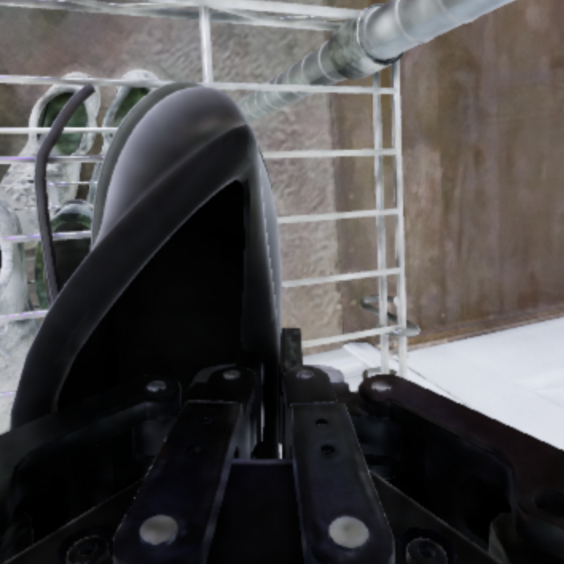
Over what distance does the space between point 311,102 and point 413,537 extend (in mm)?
802

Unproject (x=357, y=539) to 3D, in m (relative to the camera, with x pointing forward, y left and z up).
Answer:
(0.066, -0.010, -0.033)

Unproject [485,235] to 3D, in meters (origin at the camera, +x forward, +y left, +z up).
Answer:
(0.988, -0.434, 0.113)

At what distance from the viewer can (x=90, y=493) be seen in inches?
4.11

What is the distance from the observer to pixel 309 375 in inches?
4.85

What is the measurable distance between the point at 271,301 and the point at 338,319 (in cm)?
77.0

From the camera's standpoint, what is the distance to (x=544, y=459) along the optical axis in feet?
0.294

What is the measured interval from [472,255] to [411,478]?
952 millimetres

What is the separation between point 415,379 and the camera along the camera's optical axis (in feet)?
2.500

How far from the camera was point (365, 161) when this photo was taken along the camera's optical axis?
0.860 m

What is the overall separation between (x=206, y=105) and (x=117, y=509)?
81 millimetres

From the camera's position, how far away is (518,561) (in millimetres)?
78

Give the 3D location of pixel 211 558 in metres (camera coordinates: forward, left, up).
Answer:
(0.072, 0.010, -0.038)

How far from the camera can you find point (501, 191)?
0.981 metres

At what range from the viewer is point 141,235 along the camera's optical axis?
0.305 ft

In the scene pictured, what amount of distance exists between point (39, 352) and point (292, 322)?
29.76 inches

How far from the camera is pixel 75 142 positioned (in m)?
0.655
